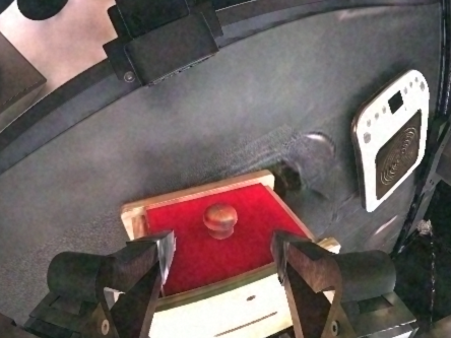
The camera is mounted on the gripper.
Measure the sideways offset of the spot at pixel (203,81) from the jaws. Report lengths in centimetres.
Just about 1.5 centimetres to the left.
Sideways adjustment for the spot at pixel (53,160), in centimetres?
Maybe 13.4 centimetres to the left.
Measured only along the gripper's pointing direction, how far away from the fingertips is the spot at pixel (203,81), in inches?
Estimated 2.2 inches.
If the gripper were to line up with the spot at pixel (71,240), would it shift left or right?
The answer is left.
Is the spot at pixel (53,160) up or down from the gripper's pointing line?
Move the gripper up.
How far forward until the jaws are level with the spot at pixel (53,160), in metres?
Looks like 0.030 metres.
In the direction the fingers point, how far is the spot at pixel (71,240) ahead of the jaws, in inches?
Around 2.3 inches to go.
